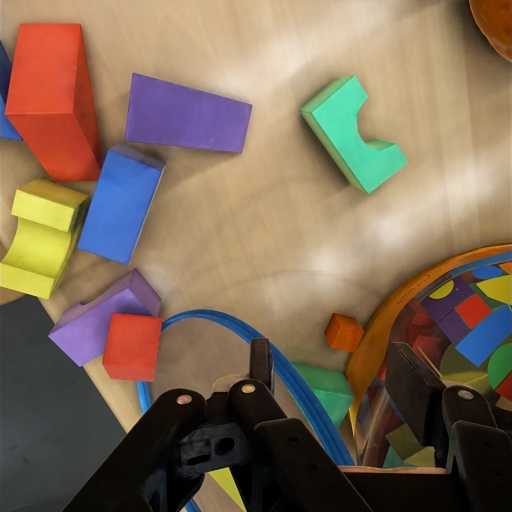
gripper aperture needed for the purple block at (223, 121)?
4 cm.
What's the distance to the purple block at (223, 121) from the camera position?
27 cm.
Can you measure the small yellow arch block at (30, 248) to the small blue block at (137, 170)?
11 cm.
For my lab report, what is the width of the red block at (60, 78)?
6 cm.
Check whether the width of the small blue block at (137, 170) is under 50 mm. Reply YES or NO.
YES.
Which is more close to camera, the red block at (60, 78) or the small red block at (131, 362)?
The red block.
